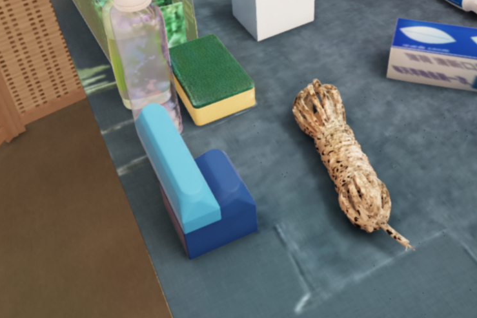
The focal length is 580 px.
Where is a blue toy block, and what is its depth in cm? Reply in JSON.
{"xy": [200, 209], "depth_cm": 45.3}
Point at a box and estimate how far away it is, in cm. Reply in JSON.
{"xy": [264, 2], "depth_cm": 68.2}
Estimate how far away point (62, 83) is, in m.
1.60
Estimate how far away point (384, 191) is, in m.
0.50
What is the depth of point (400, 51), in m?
0.63
